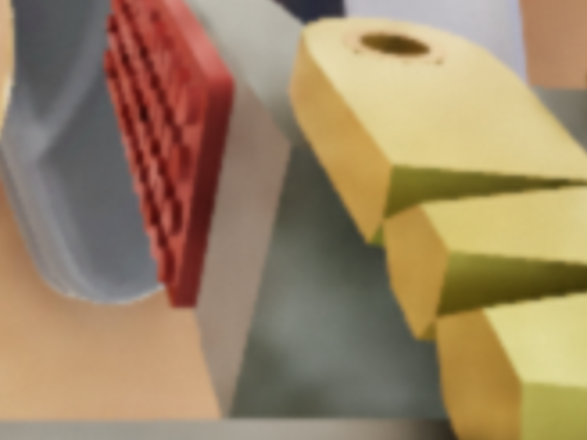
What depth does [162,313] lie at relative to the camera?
171mm

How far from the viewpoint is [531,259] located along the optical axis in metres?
0.030

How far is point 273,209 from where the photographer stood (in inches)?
1.88

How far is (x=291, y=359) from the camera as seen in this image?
0.174 ft

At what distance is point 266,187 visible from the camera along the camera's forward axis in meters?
0.049

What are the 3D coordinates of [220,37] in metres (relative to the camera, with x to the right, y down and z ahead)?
(-0.006, -0.014, 0.061)

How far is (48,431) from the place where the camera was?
2.4cm

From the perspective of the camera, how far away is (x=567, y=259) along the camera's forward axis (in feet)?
0.099

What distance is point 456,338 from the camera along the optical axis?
0.028 m

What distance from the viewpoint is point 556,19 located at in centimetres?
19.1
